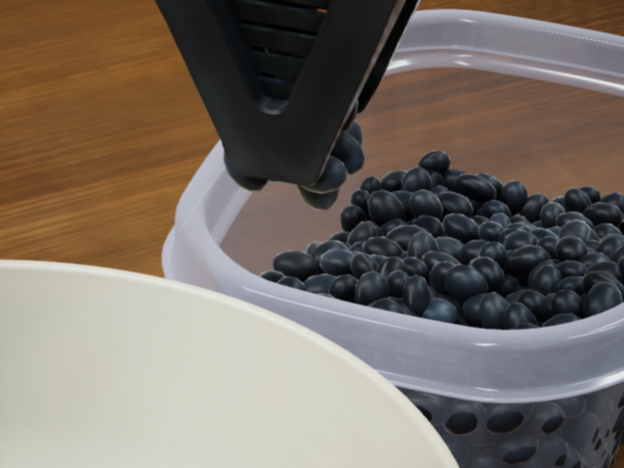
- What's the distance to the spot at [409, 1] from the camera position? In centimetres, please. Roughly is fine.
= 43
- Compute the depth of the spot at [320, 118] in camera coordinates. In centimetres, please. Roughly is fine.
= 41
- I'd like the distance from the camera to the spot at [499, 215]. In centimetres, please. Roughly is fine.
= 62
- Say the depth of the spot at [136, 435]. In centimetres, please. Roughly is fine.
= 47
- What's the depth to the spot at [230, 153]? In centimetres, please. Roughly is fine.
= 42
- Which object has the greater depth, the spot at [227, 439] or the spot at [140, 47]?
= spot at [140, 47]
